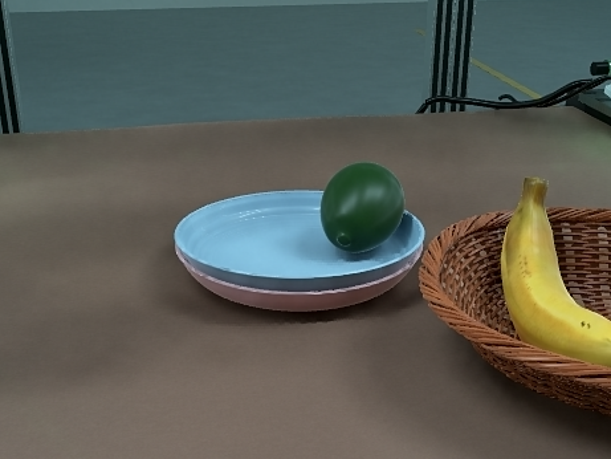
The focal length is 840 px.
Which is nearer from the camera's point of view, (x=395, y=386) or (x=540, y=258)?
(x=395, y=386)

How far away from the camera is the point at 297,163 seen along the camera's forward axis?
3.084 feet

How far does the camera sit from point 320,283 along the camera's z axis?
588 mm

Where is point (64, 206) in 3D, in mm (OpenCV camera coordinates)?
(-235, -23, 818)

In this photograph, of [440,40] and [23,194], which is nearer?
[23,194]

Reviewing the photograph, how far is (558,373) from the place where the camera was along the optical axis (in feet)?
1.43

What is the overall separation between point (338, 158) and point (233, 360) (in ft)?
1.45

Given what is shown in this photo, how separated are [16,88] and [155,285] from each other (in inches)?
37.92

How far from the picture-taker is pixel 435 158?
95.9 cm

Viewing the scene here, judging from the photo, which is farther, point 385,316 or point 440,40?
point 440,40

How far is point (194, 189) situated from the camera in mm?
864

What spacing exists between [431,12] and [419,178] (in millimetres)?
779

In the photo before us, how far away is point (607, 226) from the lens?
0.63m

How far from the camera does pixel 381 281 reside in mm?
608

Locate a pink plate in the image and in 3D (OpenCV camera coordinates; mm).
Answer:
(314, 299), at (7, 49, 595)

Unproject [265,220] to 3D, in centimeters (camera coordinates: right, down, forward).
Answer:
(-3.6, -0.8, 75.3)

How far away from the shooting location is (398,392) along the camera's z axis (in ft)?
1.72

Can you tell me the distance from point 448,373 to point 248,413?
135 millimetres

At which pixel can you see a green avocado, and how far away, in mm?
(350, 215), 650 mm
